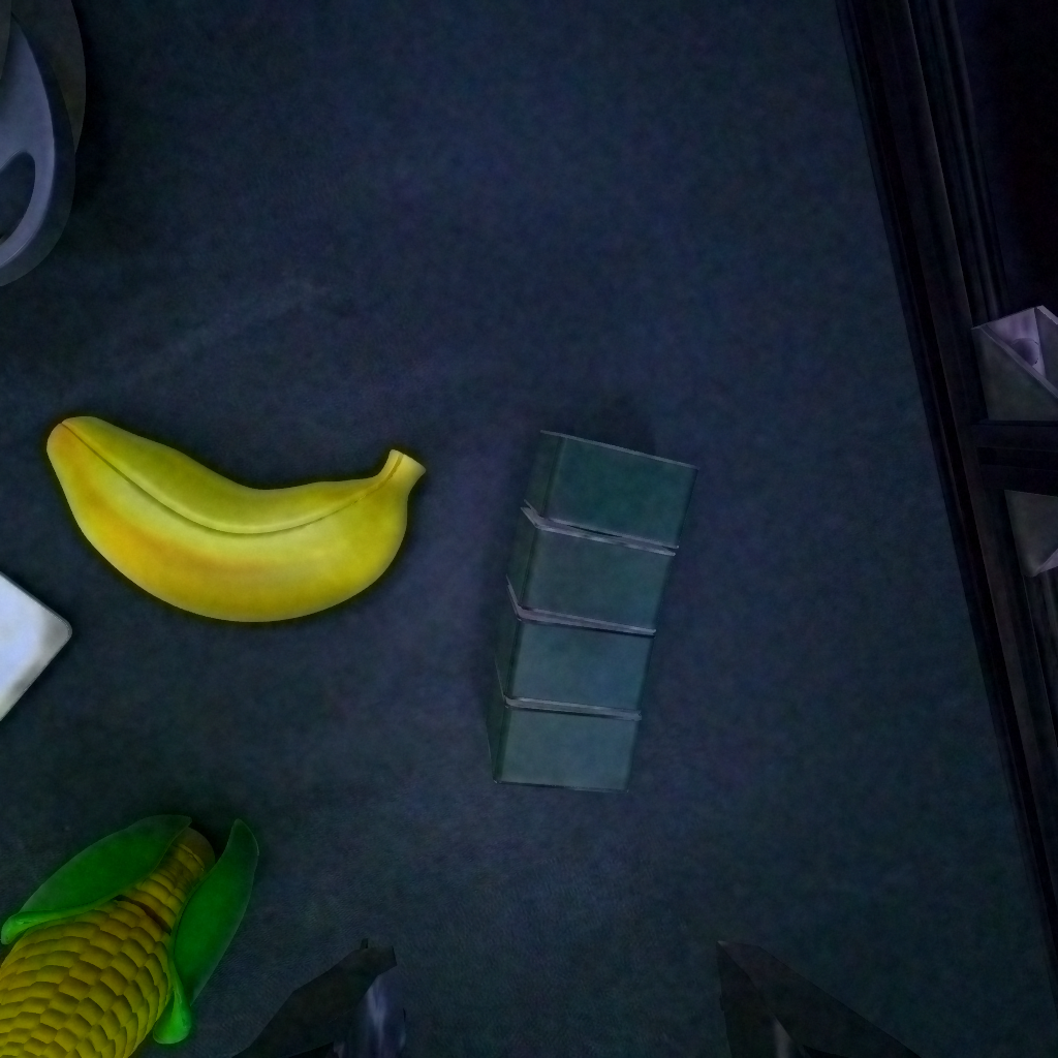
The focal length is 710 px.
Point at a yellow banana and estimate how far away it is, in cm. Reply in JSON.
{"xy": [245, 557], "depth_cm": 17.3}
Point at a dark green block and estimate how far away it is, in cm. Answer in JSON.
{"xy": [580, 495], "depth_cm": 17.5}
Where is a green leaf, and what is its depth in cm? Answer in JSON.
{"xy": [117, 865], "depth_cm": 17.8}
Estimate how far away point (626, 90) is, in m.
0.198
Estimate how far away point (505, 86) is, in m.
0.194
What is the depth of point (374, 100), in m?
0.190
